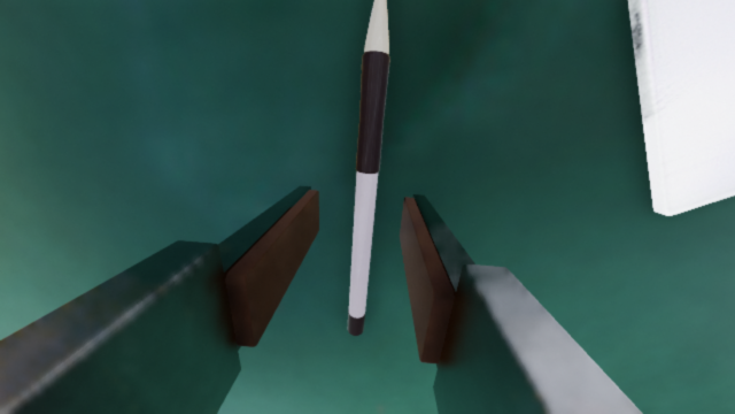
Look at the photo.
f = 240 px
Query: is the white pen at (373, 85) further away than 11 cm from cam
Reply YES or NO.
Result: NO
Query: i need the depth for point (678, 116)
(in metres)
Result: 0.08 m
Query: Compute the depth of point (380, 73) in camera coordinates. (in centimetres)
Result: 7 cm
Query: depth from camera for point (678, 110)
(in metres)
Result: 0.08 m
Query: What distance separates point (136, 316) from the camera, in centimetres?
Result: 2 cm
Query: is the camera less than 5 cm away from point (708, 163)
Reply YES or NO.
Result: NO
